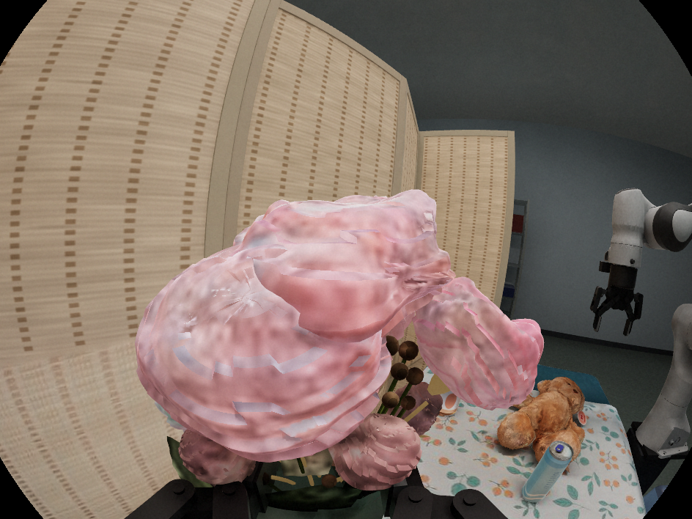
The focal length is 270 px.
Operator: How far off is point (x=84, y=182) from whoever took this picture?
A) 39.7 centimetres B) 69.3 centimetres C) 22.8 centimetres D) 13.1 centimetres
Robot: C) 22.8 centimetres
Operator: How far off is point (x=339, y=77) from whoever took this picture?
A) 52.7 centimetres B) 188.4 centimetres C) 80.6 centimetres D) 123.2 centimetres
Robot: A) 52.7 centimetres
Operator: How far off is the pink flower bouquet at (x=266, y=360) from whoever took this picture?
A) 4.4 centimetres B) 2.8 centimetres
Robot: A) 4.4 centimetres
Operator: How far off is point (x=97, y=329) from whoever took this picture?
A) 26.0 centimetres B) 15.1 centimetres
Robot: A) 26.0 centimetres
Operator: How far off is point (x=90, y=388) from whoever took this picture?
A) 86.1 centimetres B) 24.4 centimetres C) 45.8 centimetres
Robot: B) 24.4 centimetres
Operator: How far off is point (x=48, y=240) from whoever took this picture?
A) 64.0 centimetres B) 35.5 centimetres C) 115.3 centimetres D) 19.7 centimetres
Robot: D) 19.7 centimetres
